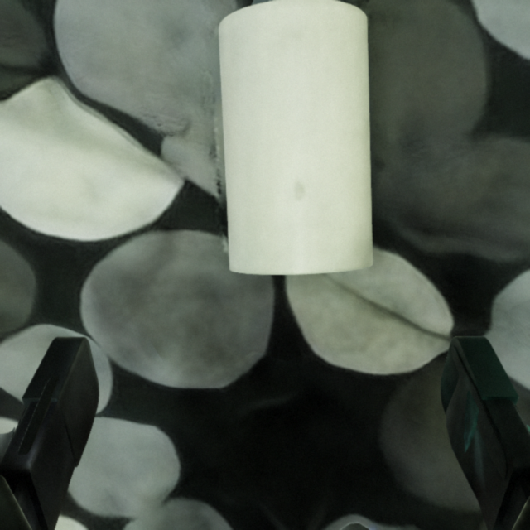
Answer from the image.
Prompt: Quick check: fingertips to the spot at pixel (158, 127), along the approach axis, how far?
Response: Estimated 12.6 centimetres.

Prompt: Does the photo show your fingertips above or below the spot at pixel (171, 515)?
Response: In the photo, the fingertips are above the spot at pixel (171, 515).

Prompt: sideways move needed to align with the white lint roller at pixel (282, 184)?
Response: 0.5 centimetres to the right.

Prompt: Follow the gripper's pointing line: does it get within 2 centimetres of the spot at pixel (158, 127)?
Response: No

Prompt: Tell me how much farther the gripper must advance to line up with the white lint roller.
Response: 7.9 centimetres more.

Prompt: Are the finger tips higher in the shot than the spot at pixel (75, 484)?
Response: Yes.

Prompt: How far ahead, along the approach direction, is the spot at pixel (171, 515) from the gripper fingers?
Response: 4.4 centimetres more.

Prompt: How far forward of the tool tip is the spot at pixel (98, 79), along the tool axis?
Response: 13.1 centimetres forward.

